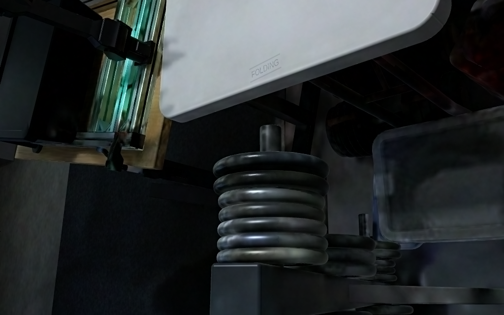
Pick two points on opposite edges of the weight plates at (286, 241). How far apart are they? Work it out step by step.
Physical span ~ 11.6 cm
Edge pixels: (217, 242), (327, 241)
Span in pixels = sqrt((327 - 217)**2 + (242 - 241)**2) = 110 px
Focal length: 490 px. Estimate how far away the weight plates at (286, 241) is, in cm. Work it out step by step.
Depth = focal length * physical span / span in pixels = 490 * 11.6 / 110 = 51.7 cm
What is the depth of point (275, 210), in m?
0.49
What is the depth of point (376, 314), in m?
1.14
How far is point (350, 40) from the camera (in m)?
0.73
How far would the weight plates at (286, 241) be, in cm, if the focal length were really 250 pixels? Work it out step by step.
Depth = focal length * physical span / span in pixels = 250 * 11.6 / 110 = 26.4 cm
